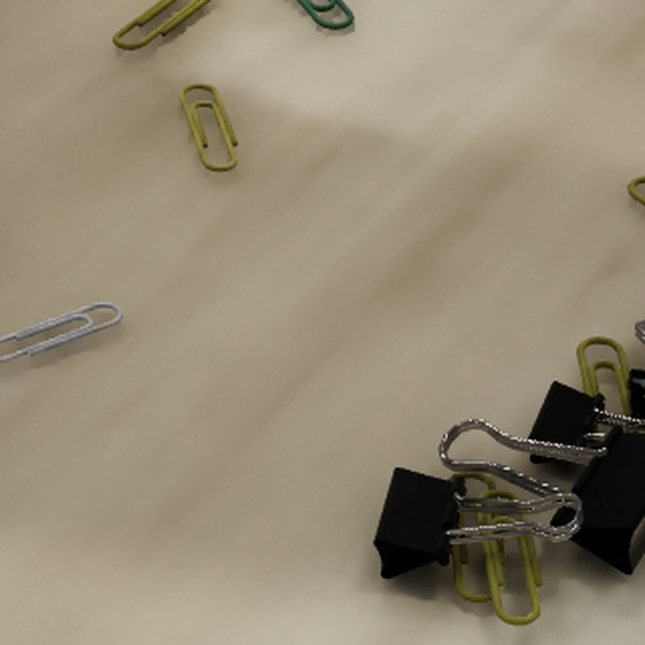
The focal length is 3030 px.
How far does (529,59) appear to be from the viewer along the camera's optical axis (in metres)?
0.626

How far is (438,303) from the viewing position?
55.4cm

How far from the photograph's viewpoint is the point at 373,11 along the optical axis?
64.0cm

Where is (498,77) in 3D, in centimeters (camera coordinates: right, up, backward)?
(3.6, 4.9, -62.0)

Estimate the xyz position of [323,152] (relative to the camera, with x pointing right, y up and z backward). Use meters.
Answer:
(0.000, 0.033, -0.595)

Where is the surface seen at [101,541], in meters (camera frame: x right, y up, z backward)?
(-0.036, -0.036, -0.496)

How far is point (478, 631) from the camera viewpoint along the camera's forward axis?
1.576ft

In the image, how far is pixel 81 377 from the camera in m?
0.532

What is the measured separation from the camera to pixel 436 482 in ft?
1.637

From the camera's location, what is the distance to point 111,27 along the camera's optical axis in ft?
2.074

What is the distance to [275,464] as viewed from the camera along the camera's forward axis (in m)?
0.514

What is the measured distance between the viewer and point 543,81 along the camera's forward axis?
2.031 ft
